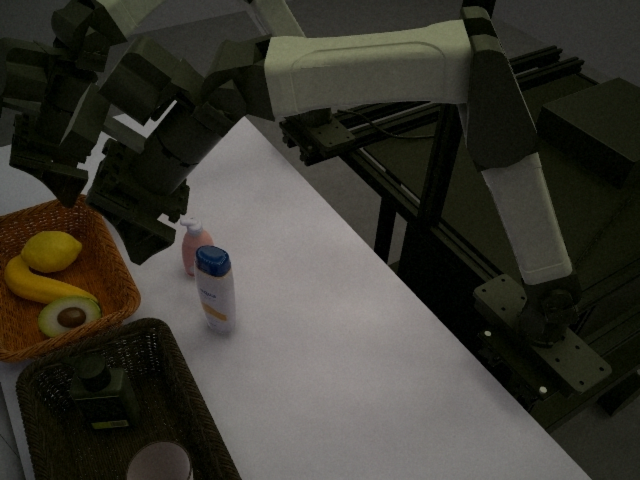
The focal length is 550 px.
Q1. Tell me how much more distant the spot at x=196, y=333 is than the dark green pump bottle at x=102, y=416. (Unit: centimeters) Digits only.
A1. 15.1

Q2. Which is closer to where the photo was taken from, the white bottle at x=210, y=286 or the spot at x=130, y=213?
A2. spot at x=130, y=213

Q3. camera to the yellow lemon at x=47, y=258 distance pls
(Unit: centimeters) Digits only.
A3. 86.4

